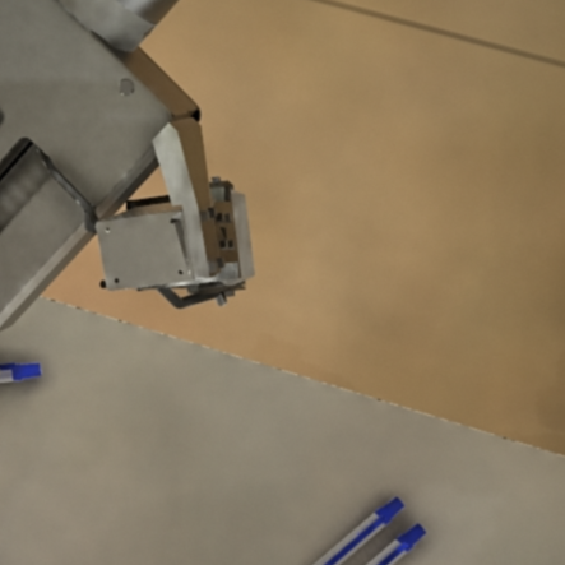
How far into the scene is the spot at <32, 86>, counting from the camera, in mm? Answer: Estimated at 422 millimetres.
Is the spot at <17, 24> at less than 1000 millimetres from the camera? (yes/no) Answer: yes
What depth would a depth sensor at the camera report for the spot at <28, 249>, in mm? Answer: Depth: 433 millimetres.
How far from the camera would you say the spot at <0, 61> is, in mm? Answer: It's roughly 423 millimetres from the lens.
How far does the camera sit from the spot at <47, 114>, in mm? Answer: I'd say 423 millimetres.
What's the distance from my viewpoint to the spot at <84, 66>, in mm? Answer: It's 417 millimetres away.
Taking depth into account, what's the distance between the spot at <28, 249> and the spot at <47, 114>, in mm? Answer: 46 millimetres or so.
